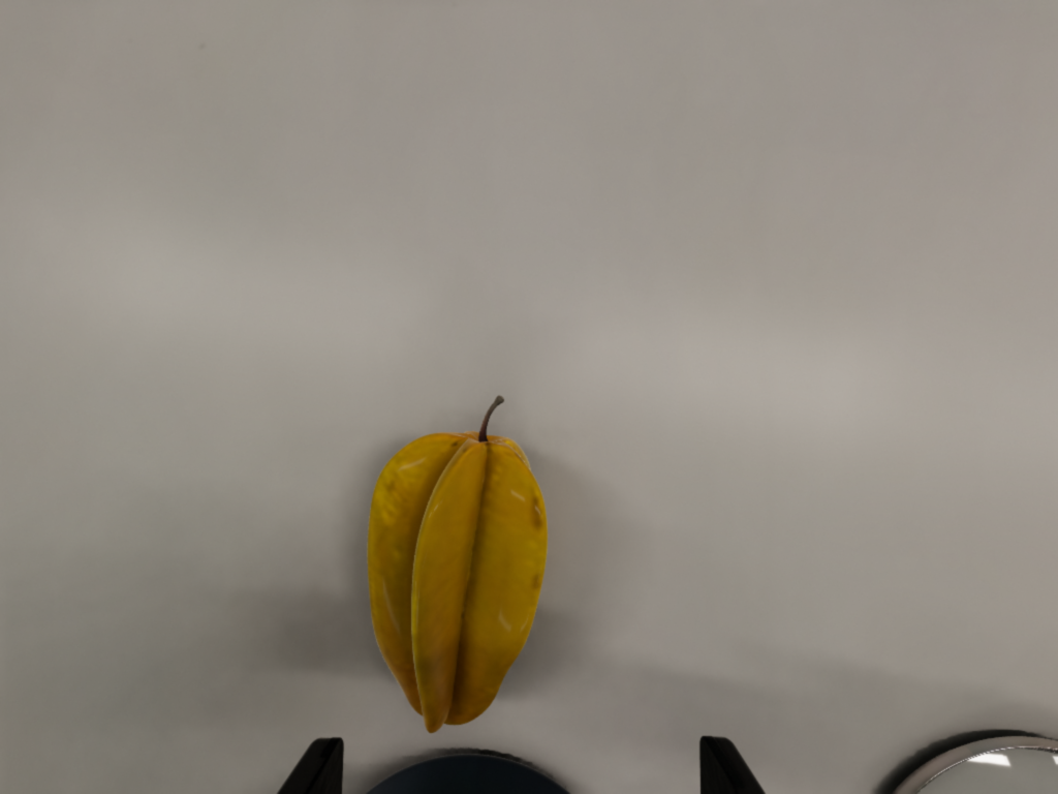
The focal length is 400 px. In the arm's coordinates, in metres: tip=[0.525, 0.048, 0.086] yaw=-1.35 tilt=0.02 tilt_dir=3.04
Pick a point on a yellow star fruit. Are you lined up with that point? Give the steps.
Yellow star fruit: at (435, 568)
Where the gripper would land: (525, 642)
Error right in the picture ~ -0.030 m
Error up in the picture ~ 0.035 m
Picture right, in the arm's axes = (cos(yaw), sin(yaw)) = (cos(-1.35), sin(-1.35)) = (0.219, -0.976)
Picture up, in the arm's axes = (-sin(yaw), cos(yaw)) = (0.976, 0.219)
Move = error right * picture right + error up * picture up = -0.030 * (0.219, -0.976) + 0.035 * (0.976, 0.219) = (0.028, 0.037) m
Target = tip + move = (0.525, 0.048) + (0.028, 0.037) = (0.553, 0.085) m
Length of the move = sqrt(0.028**2 + 0.037**2) = 0.046 m
Lined up (within 0.02 m)? 0.046 >= 0.02, so no
